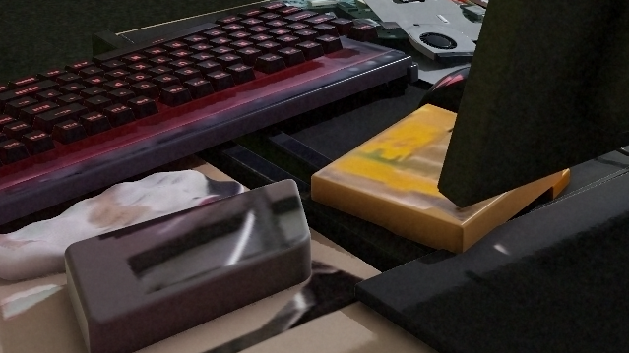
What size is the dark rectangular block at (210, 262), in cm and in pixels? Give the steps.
True span: about 13.9 cm
Edge pixels: (73, 308), (309, 230)
Span in pixels = sqrt((309 - 73)^2 + (308 - 230)^2) = 249 px
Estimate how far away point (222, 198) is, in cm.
73.2
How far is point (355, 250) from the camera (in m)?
0.712
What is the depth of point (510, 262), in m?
0.672
